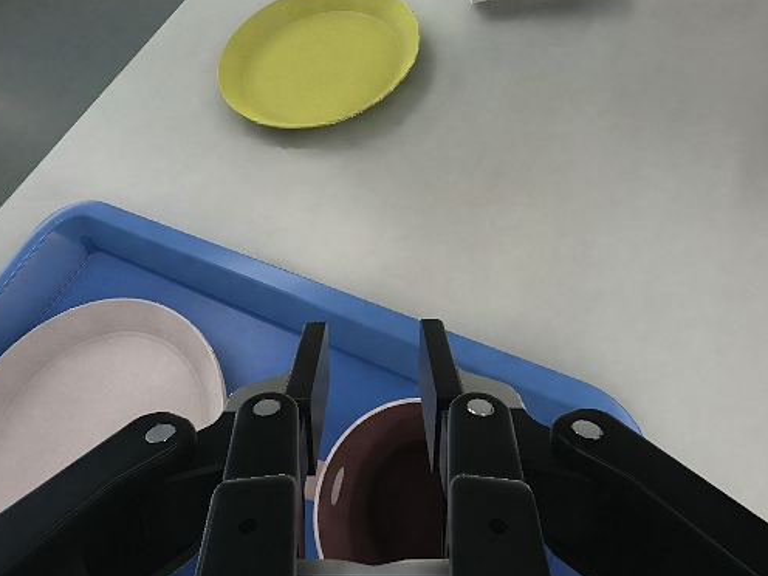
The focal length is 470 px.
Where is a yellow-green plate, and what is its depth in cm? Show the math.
Position in the image: (310, 33)
Opposite edges: (220, 89), (417, 23)
Apparent size = √((417 − 220)² + (89 − 23)²) = 208 px
Physical size ≈ 18.3 cm
Depth = focal length × physical size ÷ apparent size = 470 × 18.3 ÷ 208 = 41.4 cm
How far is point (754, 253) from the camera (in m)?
0.288
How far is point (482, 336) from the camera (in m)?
0.292
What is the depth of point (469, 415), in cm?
8.8
